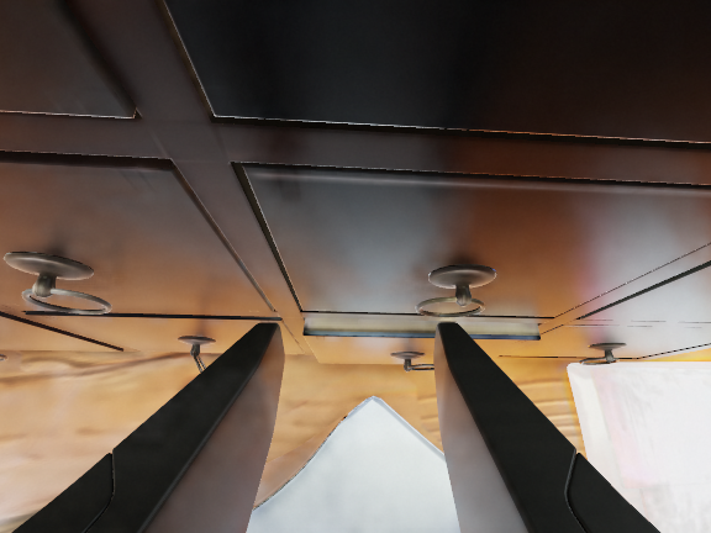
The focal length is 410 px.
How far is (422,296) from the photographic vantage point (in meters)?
0.120

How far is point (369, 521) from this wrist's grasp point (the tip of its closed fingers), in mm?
172

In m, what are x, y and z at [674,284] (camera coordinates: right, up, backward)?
(0.083, -0.005, -0.101)

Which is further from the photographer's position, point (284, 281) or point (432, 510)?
point (432, 510)

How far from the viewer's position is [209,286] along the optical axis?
0.113 meters

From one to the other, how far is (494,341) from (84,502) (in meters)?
0.135

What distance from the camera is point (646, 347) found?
0.196 m

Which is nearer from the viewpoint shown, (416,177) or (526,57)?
(526,57)

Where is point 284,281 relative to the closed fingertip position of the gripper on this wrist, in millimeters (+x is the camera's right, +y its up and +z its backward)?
(-20, 12, -26)

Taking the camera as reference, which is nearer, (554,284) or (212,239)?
(212,239)

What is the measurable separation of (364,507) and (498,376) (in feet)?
0.612

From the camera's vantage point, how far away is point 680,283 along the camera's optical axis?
10.0 centimetres

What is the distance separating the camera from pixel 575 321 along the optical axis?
0.144 metres

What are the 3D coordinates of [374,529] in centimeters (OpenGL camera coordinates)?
(1.0, -13.5, -20.9)

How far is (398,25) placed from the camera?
0.117 feet

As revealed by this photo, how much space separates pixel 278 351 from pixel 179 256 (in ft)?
0.105

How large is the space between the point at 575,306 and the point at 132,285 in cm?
13.1

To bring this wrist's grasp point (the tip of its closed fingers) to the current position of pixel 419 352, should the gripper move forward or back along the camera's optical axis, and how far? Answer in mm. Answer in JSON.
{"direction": "forward", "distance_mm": 99}

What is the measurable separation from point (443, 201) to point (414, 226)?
1.0cm

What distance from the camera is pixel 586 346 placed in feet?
0.640

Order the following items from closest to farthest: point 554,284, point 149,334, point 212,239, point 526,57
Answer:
point 526,57 → point 212,239 → point 554,284 → point 149,334

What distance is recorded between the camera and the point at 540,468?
0.151 ft

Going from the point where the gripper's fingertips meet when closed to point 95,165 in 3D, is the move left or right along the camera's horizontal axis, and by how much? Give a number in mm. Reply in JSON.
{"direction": "left", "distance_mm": 37}

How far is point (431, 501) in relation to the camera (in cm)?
21.4

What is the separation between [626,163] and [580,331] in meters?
0.127

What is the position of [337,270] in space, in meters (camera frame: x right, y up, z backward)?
(-0.004, -0.001, -0.100)

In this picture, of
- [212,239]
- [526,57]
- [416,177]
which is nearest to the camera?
[526,57]
